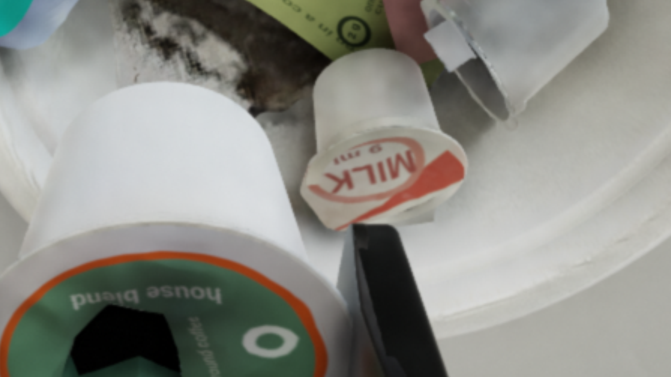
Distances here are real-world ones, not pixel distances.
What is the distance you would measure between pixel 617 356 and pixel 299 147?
0.133 metres

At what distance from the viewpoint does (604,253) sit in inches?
7.49

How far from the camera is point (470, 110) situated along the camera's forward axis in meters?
0.217

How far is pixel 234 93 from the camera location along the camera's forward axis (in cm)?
21.2

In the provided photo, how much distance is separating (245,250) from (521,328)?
0.187m

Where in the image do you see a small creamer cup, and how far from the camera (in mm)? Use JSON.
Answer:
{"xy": [392, 161], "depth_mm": 184}

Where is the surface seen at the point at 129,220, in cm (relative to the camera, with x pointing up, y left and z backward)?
(-0.4, 2.3, -10.1)

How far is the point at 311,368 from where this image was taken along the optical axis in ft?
0.388

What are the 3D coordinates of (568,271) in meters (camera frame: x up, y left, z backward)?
(-0.016, -0.045, -0.192)

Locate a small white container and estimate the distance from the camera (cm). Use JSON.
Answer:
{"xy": [520, 20], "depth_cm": 17.4}

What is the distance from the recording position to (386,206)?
0.192m

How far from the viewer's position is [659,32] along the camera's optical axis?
0.194 m

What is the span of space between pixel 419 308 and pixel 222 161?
34 millimetres

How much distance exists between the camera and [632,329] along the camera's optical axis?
285 mm

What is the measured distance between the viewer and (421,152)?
18.3 cm
